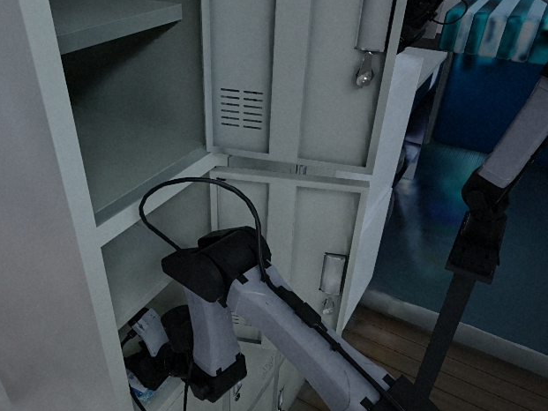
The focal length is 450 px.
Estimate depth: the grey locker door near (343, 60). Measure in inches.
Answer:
24 in.
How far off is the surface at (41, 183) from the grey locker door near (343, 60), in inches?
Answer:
16 in.
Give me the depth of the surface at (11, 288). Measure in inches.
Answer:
27 in.
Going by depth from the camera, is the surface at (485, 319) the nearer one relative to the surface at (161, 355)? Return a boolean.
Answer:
False
